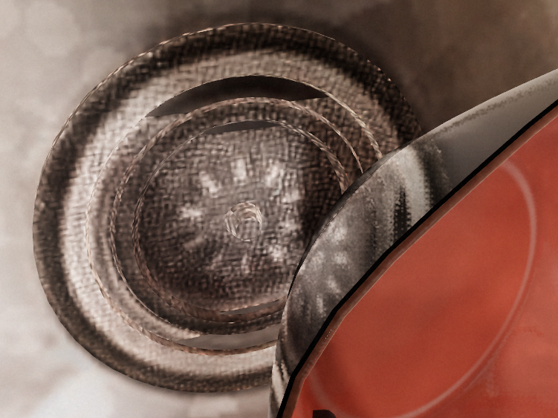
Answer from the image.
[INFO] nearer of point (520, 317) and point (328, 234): Point (328, 234)
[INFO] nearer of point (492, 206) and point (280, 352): Point (280, 352)
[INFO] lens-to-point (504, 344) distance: 0.221 meters
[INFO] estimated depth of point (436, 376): 0.207 meters
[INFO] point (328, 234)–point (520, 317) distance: 0.121 meters
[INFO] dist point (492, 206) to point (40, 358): 0.144 meters
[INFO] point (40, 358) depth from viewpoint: 0.203 meters
